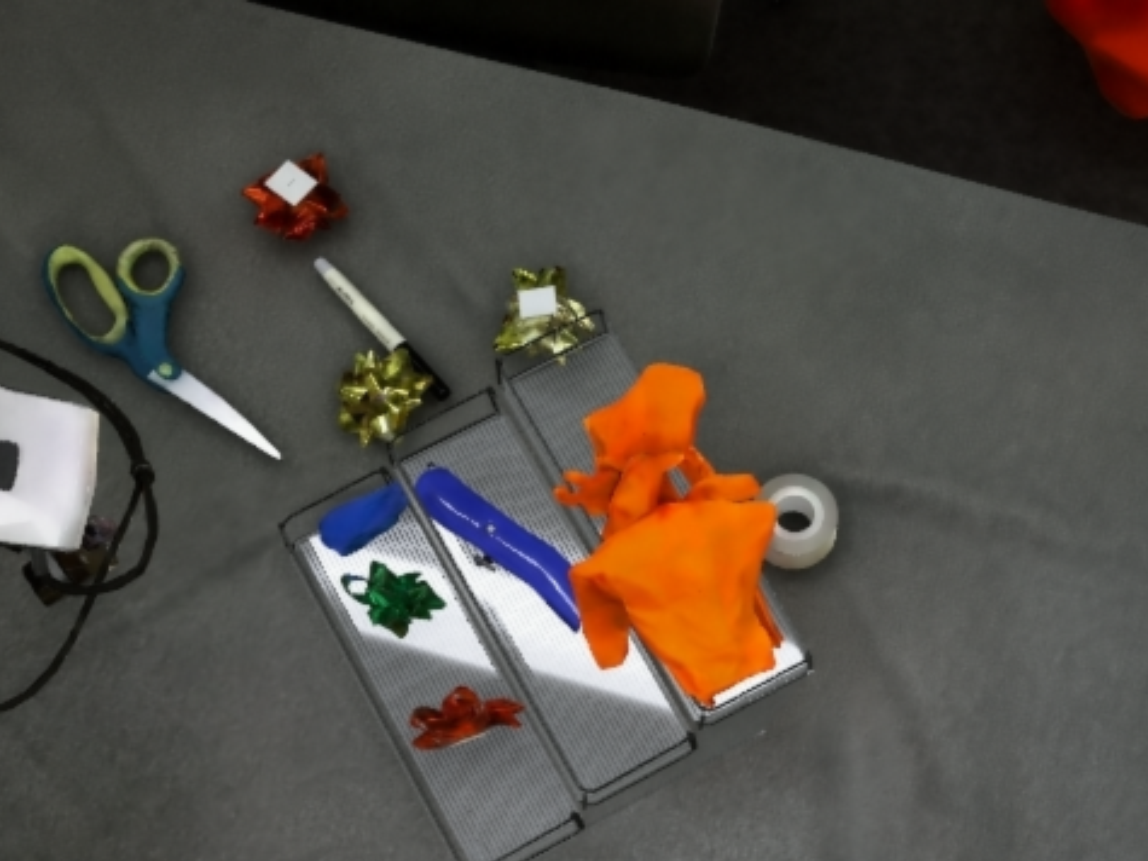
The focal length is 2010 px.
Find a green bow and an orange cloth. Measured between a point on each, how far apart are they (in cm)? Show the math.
Green bow: pixel (385, 603), depth ≈ 117.6 cm
Orange cloth: pixel (692, 574), depth ≈ 111.7 cm
Offset in the image plane ≈ 18.4 cm
Depth offset = 117.6 - 111.7 = 5.9 cm
Total distance = √(offset in the image plane² + depth offset²) = √(18.4² + 5.9²) = 19.3 cm
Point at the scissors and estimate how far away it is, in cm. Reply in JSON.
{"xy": [146, 344], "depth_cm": 128.1}
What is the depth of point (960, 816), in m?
1.217
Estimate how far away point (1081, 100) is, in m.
2.225
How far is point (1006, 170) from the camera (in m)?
2.193
